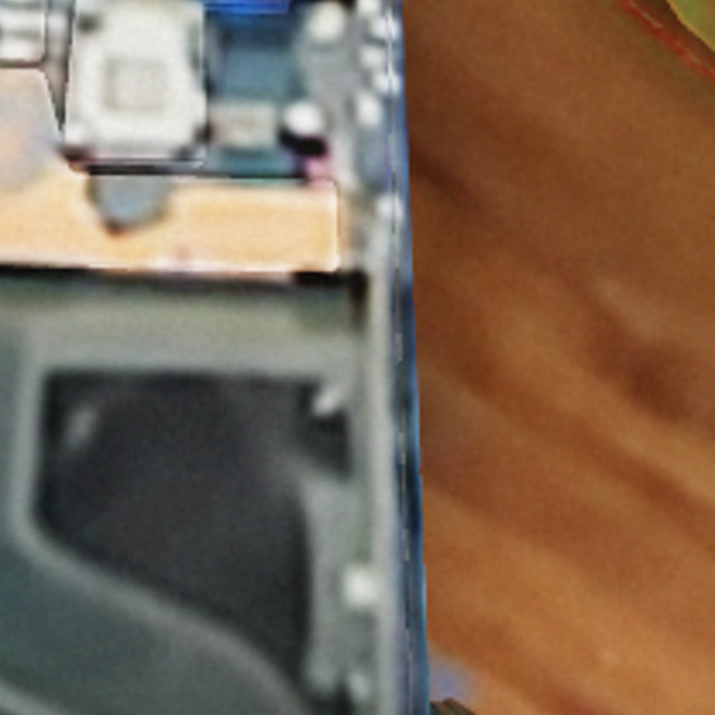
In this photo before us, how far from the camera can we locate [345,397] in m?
0.153

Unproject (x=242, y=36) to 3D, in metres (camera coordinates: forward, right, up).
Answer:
(0.167, -0.016, 0.043)

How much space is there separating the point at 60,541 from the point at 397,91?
2.87 inches

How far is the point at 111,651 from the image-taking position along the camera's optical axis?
13.9cm

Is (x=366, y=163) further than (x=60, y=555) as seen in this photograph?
Yes

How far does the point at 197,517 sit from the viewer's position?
0.145 meters

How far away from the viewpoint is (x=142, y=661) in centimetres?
13.9

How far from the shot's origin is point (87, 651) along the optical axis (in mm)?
138

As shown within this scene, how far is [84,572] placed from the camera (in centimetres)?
14.1

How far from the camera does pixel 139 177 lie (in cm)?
15.7

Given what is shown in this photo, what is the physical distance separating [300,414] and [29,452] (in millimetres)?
33

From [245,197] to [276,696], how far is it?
0.061 meters

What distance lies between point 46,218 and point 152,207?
0.044 ft

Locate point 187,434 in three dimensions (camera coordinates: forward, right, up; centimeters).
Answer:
(14.8, -2.0, -0.9)

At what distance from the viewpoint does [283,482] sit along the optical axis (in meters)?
0.148

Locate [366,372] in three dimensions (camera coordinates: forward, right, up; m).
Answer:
(0.155, 0.001, -0.002)

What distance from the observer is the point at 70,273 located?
15.2 cm

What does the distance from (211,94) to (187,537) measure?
59 mm

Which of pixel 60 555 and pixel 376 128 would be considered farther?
pixel 376 128

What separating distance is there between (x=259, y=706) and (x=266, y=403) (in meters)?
0.035
